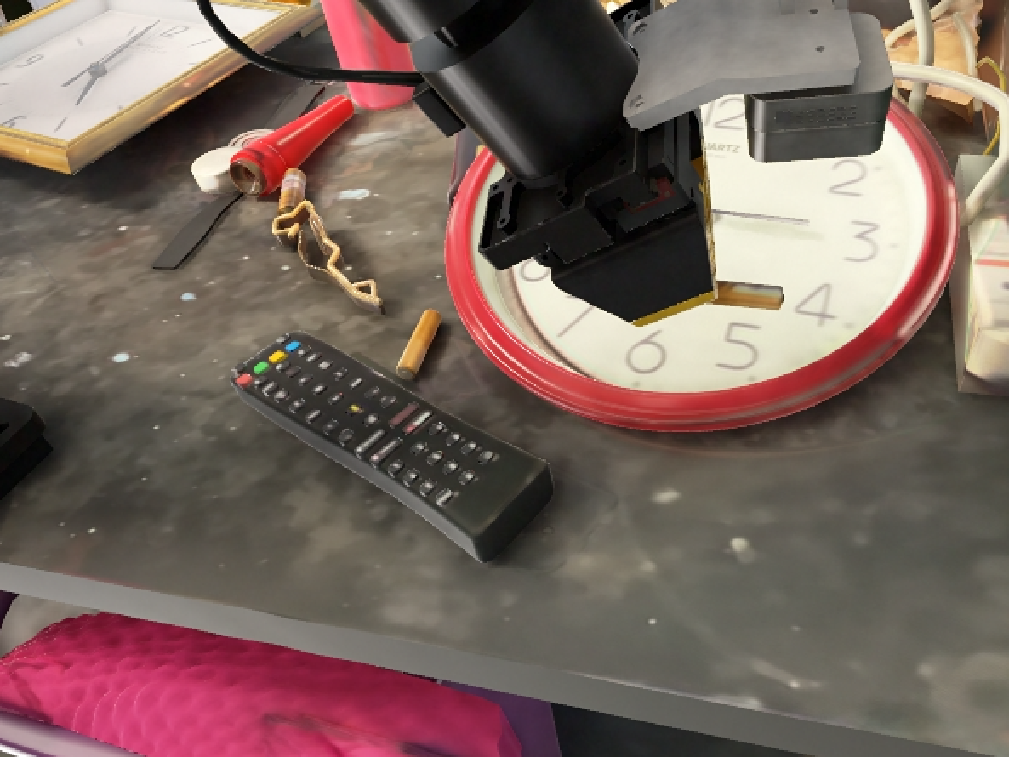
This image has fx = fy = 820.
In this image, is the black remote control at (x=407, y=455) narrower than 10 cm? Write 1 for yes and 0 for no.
1
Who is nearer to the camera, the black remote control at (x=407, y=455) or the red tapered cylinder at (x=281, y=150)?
black remote control
